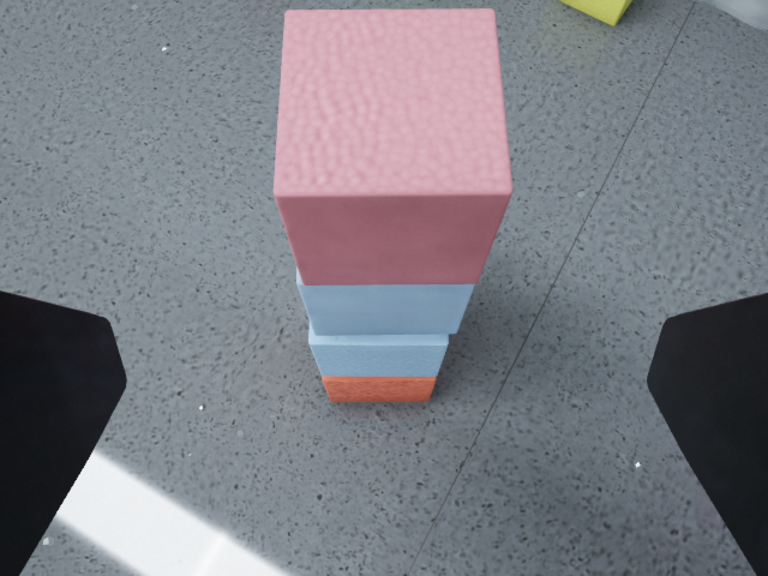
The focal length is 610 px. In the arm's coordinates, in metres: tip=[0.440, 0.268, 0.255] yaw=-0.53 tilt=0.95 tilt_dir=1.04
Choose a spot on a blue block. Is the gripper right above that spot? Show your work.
Blue block: at (418, 347)
Going straight down, the gripper lands at: (384, 481)
Offset right in the picture ≈ 0.014 m
Offset up in the picture ≈ 0.044 m
Picture right, in the arm's axes = (cos(yaw), sin(yaw)) = (cos(-0.53), sin(-0.53)) = (0.863, -0.506)
Picture up, in the arm's axes = (-sin(yaw), cos(yaw)) = (0.506, 0.863)
Move = offset right × picture right + offset up × picture up = 0.014 × (0.863, -0.506) + 0.044 × (0.506, 0.863) = (0.034, 0.031) m
Goal = tip + move = (0.440, 0.268) + (0.034, 0.031) = (0.474, 0.299) m
Distance to move = √(0.034² + 0.031²) = 0.046 m
Lined up (within 0.02 m)? 0.046 ≥ 0.02, so no
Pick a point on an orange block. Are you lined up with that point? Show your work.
Orange block: at (406, 388)
Going straight down, the gripper lands at: (384, 481)
Offset right in the picture ≈ 0.011 m
Offset up in the picture ≈ 0.042 m
Picture right, in the arm's axes = (cos(yaw), sin(yaw)) = (cos(-0.53), sin(-0.53)) = (0.863, -0.506)
Picture up, in the arm's axes = (-sin(yaw), cos(yaw)) = (0.506, 0.863)
Move = offset right × picture right + offset up × picture up = 0.011 × (0.863, -0.506) + 0.042 × (0.506, 0.863) = (0.031, 0.031) m
Goal = tip + move = (0.440, 0.268) + (0.031, 0.031) = (0.471, 0.299) m
Distance to move = √(0.031² + 0.031²) = 0.044 m
Lined up (within 0.02 m)? 0.044 ≥ 0.02, so no
